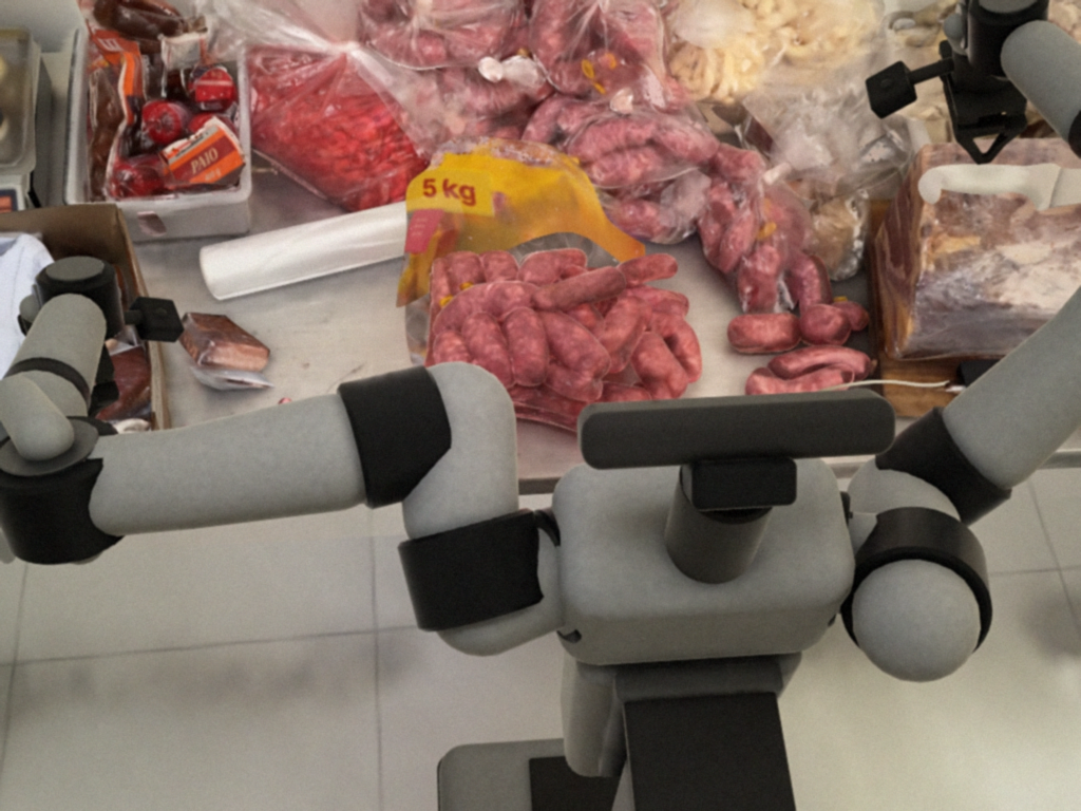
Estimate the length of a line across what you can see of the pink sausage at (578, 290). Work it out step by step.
Real size ≈ 10.8 cm
Opposite edges: (535, 304), (624, 277)
Apparent size = √((624 - 535)² + (304 - 277)²) = 93 px
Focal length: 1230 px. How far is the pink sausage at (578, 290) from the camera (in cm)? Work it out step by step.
Depth = focal length × real size / apparent size = 1230 × 10.8 / 93 = 142.8 cm
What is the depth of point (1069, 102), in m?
0.943
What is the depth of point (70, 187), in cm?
146.8
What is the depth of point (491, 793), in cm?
184.3
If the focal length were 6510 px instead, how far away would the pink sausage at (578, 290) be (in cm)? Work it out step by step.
Depth = focal length × real size / apparent size = 6510 × 10.8 / 93 = 756.0 cm
